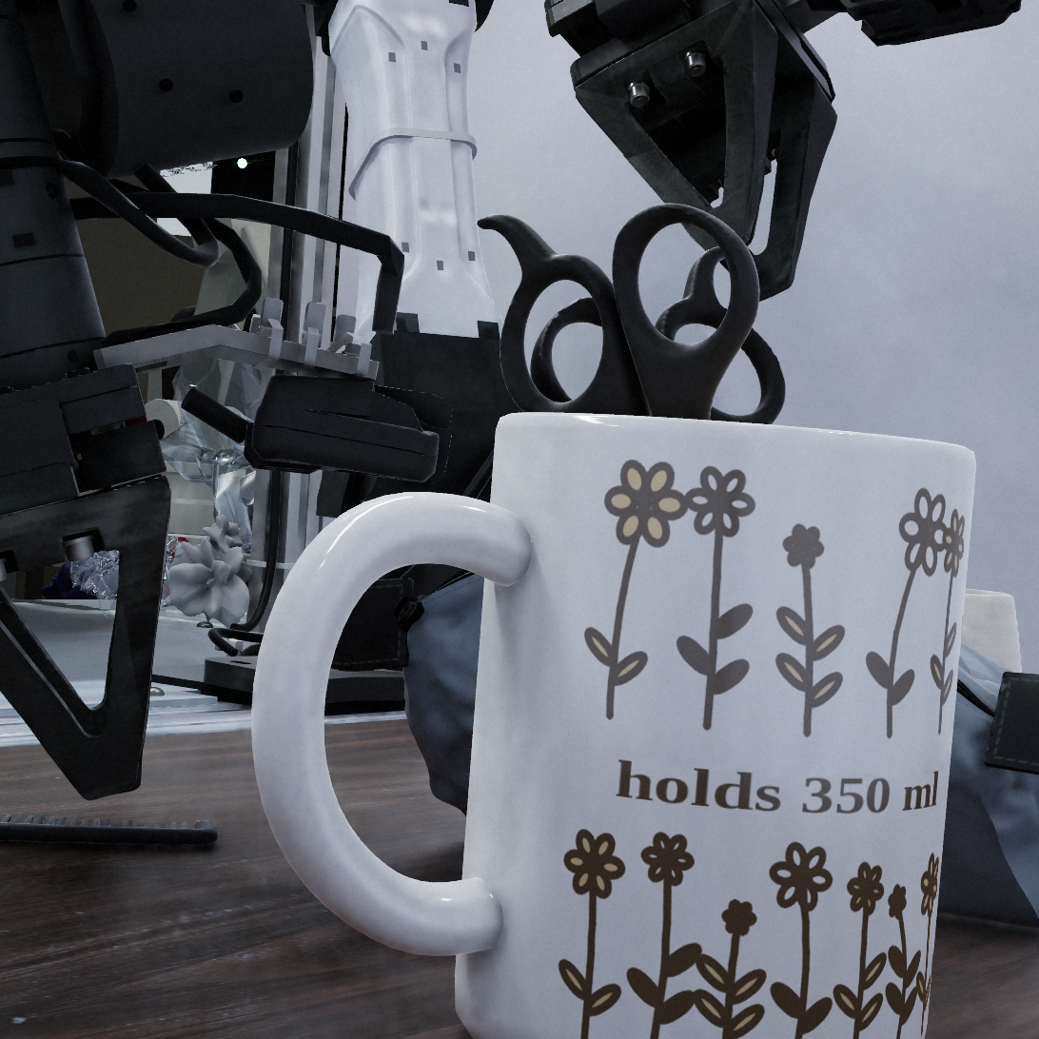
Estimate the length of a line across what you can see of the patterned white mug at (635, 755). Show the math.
Real size ≈ 11.9 cm
Edges: (251, 722), (948, 783)
Apparent size = √((948 − 251)² + (783 − 722)²) = 700 px
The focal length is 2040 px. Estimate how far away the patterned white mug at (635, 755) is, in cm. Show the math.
Depth = focal length × real size ÷ apparent size = 2040 × 11.9 ÷ 700 = 34.7 cm
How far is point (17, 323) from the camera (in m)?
0.506
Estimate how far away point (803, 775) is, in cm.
33.4
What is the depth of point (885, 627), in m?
0.338
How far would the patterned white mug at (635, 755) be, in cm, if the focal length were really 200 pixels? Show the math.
Depth = focal length × real size ÷ apparent size = 200 × 11.9 ÷ 700 = 3.4 cm
